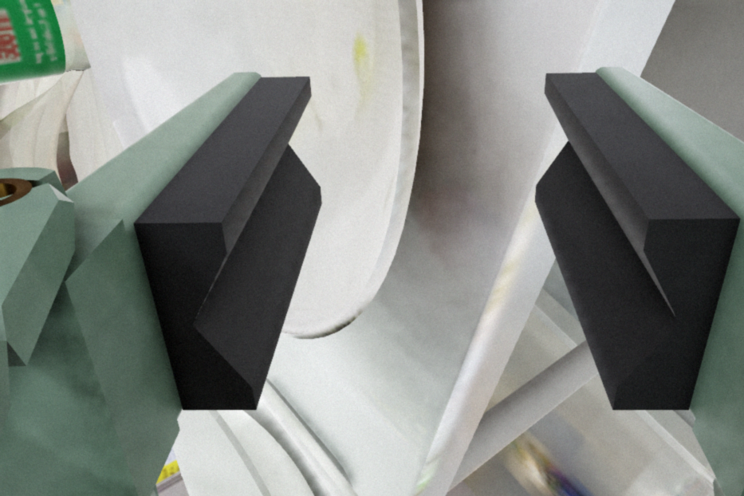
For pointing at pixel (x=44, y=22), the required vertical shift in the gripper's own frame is down.
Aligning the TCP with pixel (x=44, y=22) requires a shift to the left.
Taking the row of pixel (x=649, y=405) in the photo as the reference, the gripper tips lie above it.
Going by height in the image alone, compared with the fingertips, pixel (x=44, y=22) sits higher.
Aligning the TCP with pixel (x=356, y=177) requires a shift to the left.
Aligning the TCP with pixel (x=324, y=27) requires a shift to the left.
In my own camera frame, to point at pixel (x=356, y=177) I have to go down.
